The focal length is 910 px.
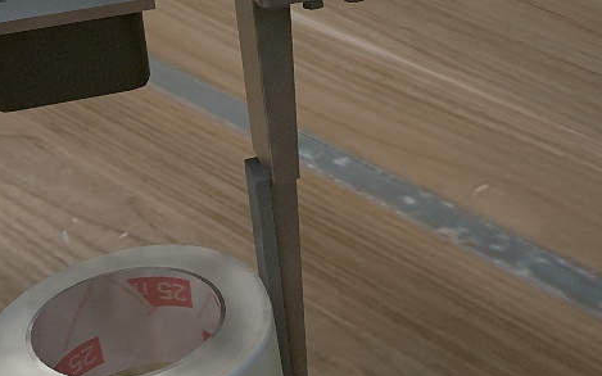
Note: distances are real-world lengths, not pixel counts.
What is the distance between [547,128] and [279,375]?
28.3 cm

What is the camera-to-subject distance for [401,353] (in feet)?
1.077

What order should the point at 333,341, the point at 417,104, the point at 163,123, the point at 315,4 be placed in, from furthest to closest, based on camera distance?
the point at 417,104 → the point at 163,123 → the point at 333,341 → the point at 315,4

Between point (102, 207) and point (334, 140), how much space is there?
11.4cm

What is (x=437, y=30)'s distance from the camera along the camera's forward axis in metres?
0.514

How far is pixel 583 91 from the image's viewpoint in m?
0.474

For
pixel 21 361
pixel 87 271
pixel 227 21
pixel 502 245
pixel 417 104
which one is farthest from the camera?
pixel 227 21

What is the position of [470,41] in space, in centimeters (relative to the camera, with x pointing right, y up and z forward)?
(9.4, 8.1, 50.6)

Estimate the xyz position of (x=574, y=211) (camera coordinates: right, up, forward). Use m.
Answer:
(0.118, -0.010, 0.398)

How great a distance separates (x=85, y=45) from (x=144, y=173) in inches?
10.77

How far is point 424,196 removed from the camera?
39.8cm

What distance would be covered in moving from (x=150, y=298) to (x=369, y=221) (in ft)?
0.565

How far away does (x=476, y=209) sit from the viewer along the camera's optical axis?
39.4 centimetres

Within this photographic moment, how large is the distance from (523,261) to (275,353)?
0.197 metres

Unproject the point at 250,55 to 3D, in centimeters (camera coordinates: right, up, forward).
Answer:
(-1.0, 2.7, 18.3)

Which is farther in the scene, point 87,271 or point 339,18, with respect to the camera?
point 339,18

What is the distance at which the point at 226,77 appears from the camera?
1.508 ft

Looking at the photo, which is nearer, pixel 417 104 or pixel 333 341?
pixel 333 341

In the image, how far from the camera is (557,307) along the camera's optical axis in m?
0.352

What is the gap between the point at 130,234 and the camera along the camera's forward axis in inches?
14.36

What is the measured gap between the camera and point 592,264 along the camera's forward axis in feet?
1.222

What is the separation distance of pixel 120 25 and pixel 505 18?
43.8 cm

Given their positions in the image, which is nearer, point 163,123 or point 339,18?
point 163,123
